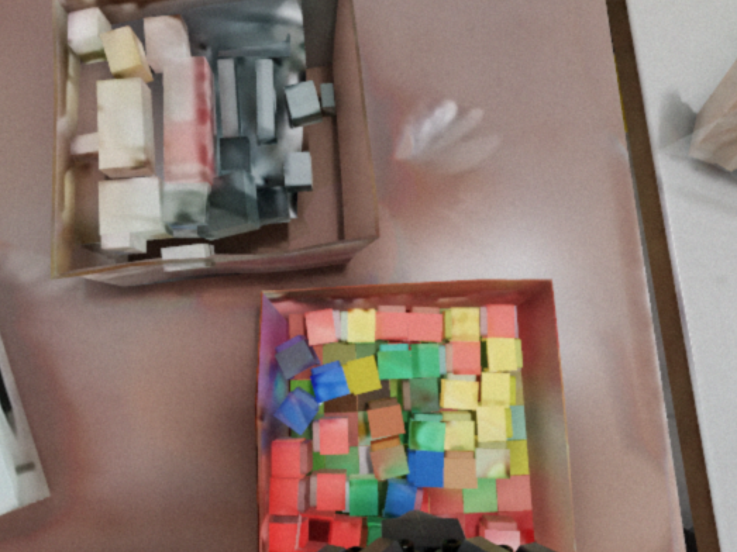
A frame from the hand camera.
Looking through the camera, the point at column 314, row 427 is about 255 mm away.
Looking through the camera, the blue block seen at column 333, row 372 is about 257 mm away.
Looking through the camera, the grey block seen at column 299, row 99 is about 252 mm away.
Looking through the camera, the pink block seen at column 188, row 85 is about 241 mm away.
